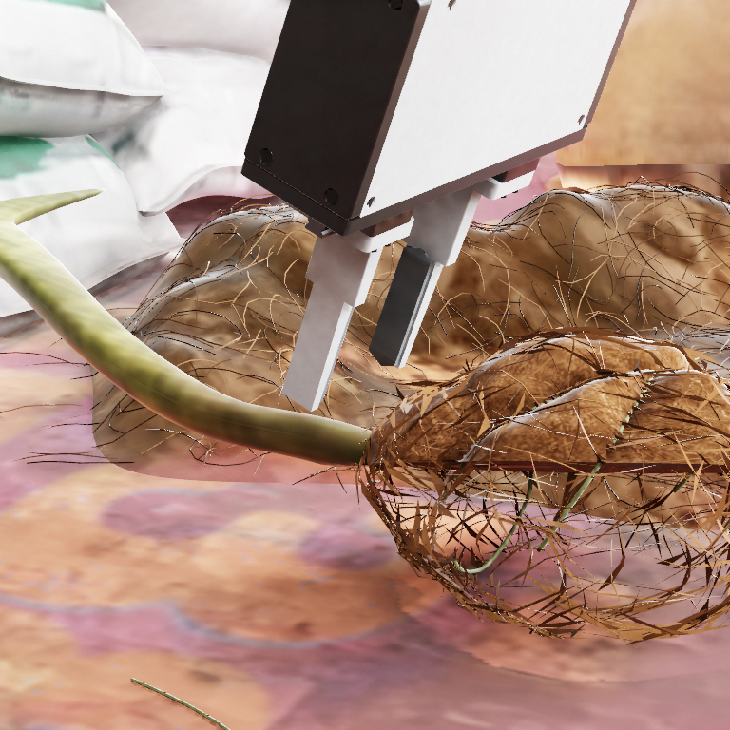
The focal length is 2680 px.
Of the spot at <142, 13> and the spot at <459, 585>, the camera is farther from the spot at <142, 13>.
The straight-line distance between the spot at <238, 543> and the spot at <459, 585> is 0.088 meters.
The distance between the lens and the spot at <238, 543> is 0.971 meters.
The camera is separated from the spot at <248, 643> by 0.888 meters.
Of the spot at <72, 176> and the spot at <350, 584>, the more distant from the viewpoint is the spot at <72, 176>.
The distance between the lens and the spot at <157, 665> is 0.871 meters.
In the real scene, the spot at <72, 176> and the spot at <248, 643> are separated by 0.410 meters, point to point.
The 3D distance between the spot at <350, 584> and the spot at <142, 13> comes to 0.475 meters.
